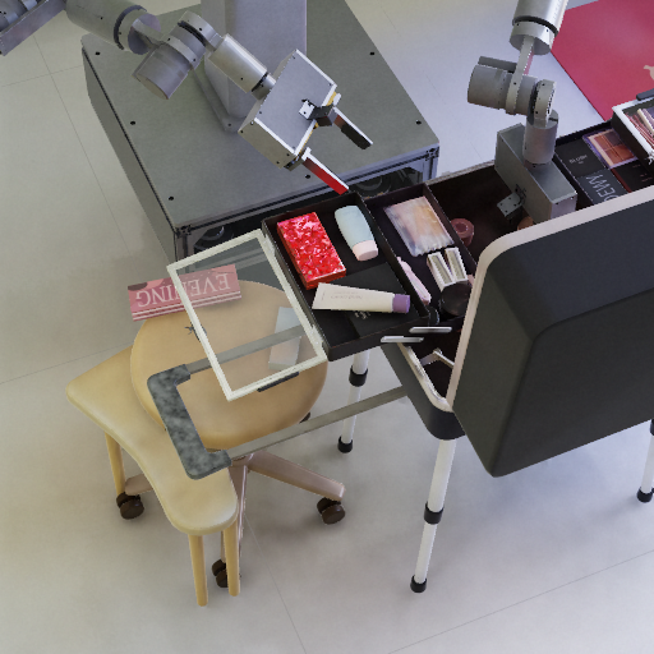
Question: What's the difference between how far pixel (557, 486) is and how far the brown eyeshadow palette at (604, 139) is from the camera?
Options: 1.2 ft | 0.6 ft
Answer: 1.2 ft

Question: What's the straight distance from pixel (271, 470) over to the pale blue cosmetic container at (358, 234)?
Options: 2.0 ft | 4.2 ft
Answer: 2.0 ft

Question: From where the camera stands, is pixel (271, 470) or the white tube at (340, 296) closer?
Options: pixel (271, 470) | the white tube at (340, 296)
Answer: the white tube at (340, 296)

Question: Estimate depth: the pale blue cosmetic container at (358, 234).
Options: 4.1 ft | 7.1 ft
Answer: 7.1 ft

